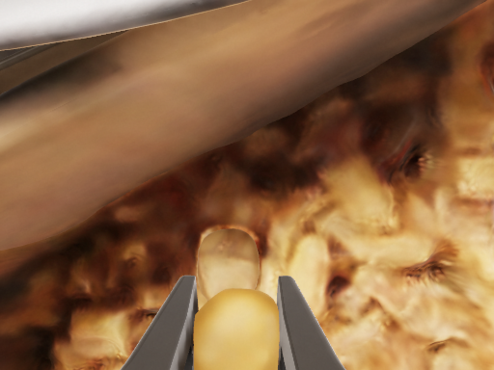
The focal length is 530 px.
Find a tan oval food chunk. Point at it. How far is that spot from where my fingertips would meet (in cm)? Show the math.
Where the fingertips would meet: at (237, 293), depth ≈ 12.1 cm
Tan oval food chunk: at (231, 264), depth ≈ 19.5 cm
Forward = object depth − fingertip depth = 19.5 − 12.1 = 7.4 cm
Right of the fingertips ≈ -0.4 cm
Down from the fingertips ≈ 0.4 cm
Distance = √(forward² + right² + down²) = √(7.4² + (-0.4)² + 0.4²) = 7.4 cm
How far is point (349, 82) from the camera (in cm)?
19.8
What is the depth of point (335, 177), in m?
0.191
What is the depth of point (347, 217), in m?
0.197
